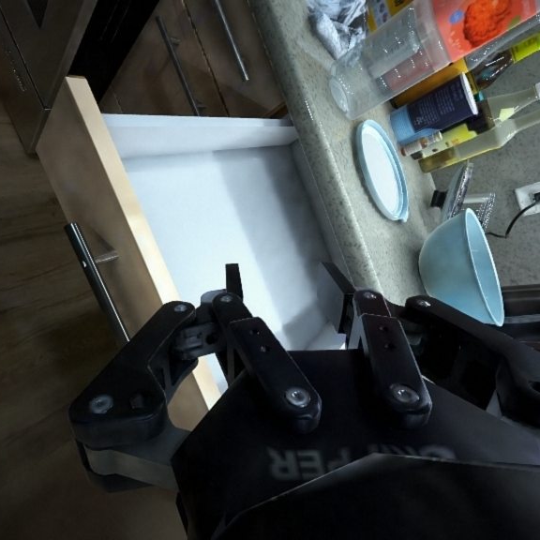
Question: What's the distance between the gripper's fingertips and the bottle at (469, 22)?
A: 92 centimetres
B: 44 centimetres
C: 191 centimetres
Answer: B

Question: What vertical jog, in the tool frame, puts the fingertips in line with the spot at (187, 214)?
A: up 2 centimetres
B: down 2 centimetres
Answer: B

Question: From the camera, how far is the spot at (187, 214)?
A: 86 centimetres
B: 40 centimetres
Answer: B

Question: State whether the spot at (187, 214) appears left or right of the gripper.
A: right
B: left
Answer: B

